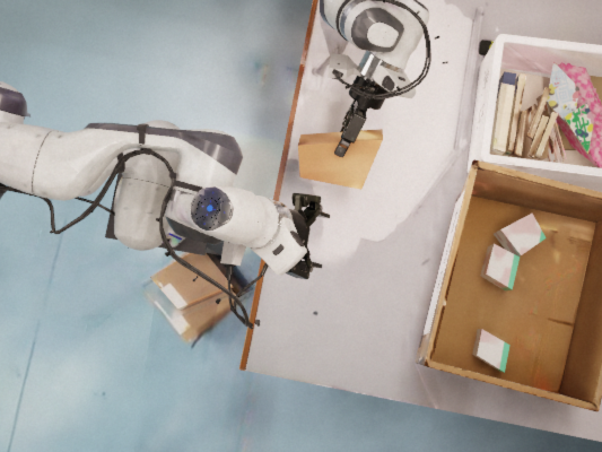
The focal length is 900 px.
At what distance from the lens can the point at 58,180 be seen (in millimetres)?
1425

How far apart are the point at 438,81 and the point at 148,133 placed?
2.885 ft

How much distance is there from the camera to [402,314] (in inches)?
80.24

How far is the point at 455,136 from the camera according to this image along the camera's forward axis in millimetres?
2078

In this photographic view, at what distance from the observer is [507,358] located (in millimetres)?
2001

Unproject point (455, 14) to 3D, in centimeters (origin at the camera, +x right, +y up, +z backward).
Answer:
(36.5, 49.9, -211.0)

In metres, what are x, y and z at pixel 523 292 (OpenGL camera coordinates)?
(0.501, -0.149, -2.016)

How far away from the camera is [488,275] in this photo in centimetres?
194.6

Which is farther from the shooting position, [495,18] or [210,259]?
[210,259]

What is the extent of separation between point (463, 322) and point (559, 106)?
518 millimetres

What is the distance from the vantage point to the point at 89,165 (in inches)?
56.51

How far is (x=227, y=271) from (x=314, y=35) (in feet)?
2.58

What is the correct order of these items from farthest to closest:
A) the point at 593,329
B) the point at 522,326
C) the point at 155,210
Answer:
the point at 522,326 → the point at 593,329 → the point at 155,210

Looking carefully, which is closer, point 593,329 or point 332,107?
point 593,329

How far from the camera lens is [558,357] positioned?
2.00 metres

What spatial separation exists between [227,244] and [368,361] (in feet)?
2.00

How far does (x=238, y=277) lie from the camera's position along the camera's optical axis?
9.129ft
